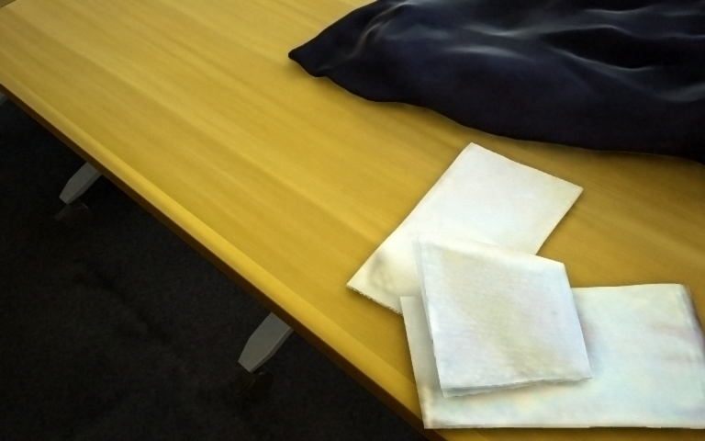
> Out of the point at x=109, y=226 and the point at x=522, y=416, which is closer in?
point at x=522, y=416
> distance from camera to the white folded paper at x=478, y=339 in millimeters?
469
> Range to the point at x=357, y=376 in millimeters?
519
> So how far away from us is the point at x=328, y=299 in this picture in millimeters?
552
> please estimate depth for the point at x=193, y=20
Measure in millimeters.
897
